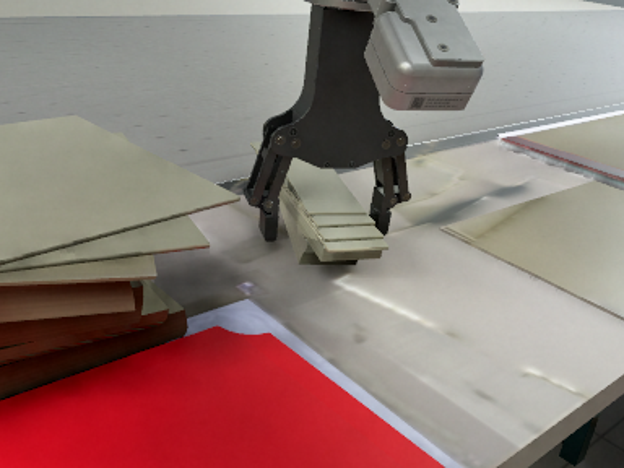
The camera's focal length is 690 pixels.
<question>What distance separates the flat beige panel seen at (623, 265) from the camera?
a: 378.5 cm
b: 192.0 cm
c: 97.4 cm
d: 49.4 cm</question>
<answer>d</answer>
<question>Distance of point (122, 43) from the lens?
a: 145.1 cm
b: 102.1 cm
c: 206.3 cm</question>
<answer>b</answer>
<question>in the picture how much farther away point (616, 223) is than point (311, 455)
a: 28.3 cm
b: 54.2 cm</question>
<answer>a</answer>
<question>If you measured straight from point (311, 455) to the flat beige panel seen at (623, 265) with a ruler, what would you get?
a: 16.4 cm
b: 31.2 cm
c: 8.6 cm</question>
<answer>b</answer>
